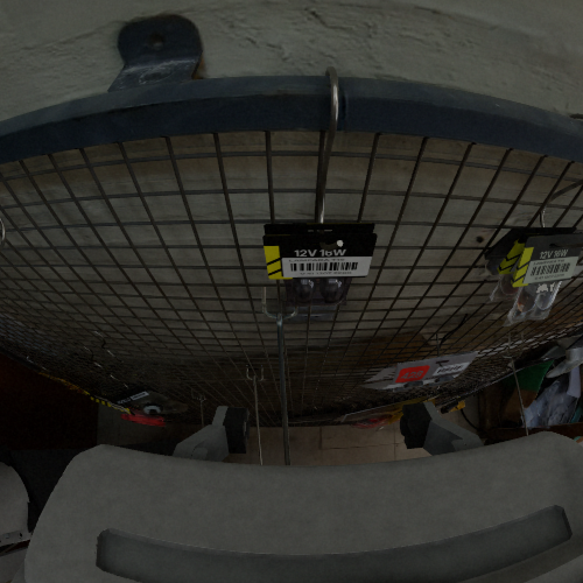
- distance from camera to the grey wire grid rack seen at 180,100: 115 millimeters
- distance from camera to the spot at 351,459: 1378 millimeters
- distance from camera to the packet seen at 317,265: 186 millimeters
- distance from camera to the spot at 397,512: 85 millimeters
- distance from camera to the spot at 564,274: 184 millimeters
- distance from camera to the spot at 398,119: 123 millimeters
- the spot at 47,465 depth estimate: 515 millimeters
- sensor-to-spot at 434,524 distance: 78 millimeters
